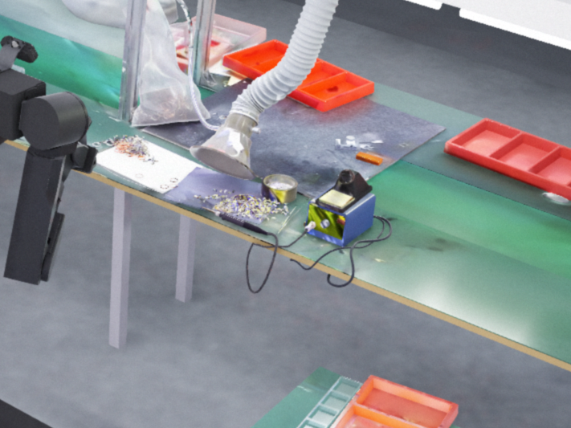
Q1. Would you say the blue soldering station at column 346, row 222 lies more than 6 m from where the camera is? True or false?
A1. False

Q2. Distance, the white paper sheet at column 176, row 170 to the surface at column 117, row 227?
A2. 0.53 m

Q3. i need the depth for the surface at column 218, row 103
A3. 4.63 m

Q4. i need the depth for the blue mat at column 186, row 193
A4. 4.11 m

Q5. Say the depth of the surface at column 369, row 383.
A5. 3.91 m

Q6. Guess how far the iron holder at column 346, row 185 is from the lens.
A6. 3.93 m

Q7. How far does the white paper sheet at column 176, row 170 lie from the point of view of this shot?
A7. 4.22 m

